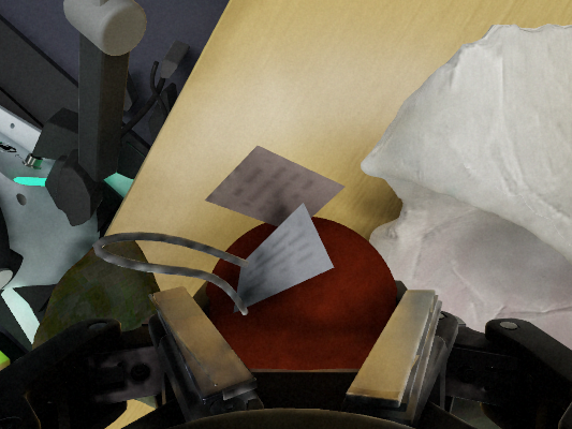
Relative to the camera, is the spot at 453,306 farther off than the spot at 229,193?
=> Yep.
Relative to the camera, is the spot at 331,396 farther off than the spot at 245,319?
=> Nope.
Relative to the camera, is the spot at 365,78 farther off than the spot at 545,335?
=> Yep.
What distance separates the spot at 545,335 from the spot at 245,319?
=> 8.5 centimeters.
Let me know the depth of the spot at 231,82.
=> 31.2 centimeters.
Please give distance of the spot at 231,82 from the spot at 331,396.
=> 26.9 centimeters.
how far between the spot at 365,78 and the spot at 229,193
=> 19.3 centimeters.
